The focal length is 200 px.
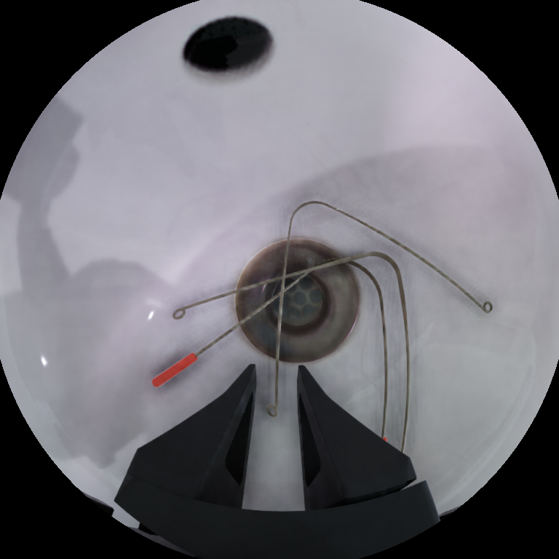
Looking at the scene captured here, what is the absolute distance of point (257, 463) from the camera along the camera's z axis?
8.1cm

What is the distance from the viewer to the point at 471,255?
0.078 metres

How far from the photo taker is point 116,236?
0.067m

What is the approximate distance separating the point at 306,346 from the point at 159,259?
99mm

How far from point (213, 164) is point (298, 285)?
9.4 centimetres

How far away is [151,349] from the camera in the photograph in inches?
3.78

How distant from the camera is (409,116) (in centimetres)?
5.2

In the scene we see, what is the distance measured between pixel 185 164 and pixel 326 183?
0.069 metres

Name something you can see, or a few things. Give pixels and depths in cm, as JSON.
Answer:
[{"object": "red tipped bent wire", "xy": [175, 367], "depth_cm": 8.9}, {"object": "bent metal wire", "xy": [276, 386], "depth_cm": 10.1}]

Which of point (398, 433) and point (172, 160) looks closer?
point (172, 160)

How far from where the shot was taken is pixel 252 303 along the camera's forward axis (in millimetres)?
121

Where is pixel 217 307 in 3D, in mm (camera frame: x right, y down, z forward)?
(-38, 17, 116)

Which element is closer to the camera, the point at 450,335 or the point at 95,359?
the point at 95,359

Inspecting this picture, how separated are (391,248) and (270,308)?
8.7 cm

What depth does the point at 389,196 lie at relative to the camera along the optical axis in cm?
9.5

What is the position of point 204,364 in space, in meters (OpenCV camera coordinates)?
(-0.047, 0.053, 0.111)

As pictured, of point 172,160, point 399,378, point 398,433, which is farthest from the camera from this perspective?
point 399,378

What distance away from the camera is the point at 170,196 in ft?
0.233
